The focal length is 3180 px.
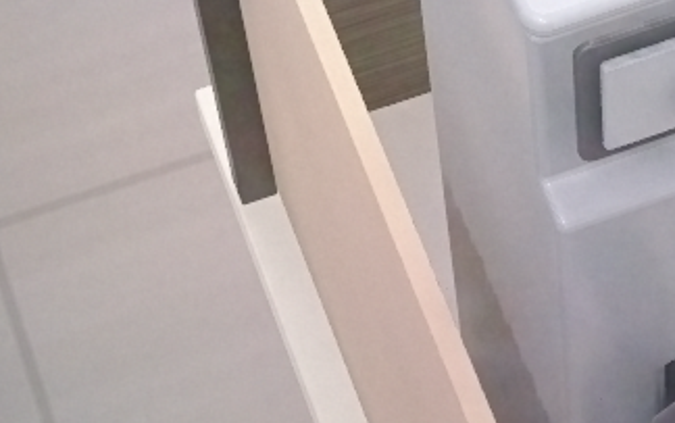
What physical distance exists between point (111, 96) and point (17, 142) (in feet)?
0.282

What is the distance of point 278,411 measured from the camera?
2.475 metres

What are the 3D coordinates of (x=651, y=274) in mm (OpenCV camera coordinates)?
(111, 22, 1126)

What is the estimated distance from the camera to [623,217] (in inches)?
42.82

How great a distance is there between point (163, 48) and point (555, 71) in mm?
1650

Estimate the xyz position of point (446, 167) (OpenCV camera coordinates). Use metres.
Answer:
(0.045, -0.018, 1.297)

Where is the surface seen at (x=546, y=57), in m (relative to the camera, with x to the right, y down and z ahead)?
(0.068, -0.050, 1.024)

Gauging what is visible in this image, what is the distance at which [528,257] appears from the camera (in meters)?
1.164

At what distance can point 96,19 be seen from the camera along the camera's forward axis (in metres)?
2.689

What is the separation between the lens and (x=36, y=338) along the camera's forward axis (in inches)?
99.61

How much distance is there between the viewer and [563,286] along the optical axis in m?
1.115

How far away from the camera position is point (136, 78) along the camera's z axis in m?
2.653

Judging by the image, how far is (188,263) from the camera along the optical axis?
2.554 m

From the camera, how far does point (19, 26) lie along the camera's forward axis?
2.692 metres
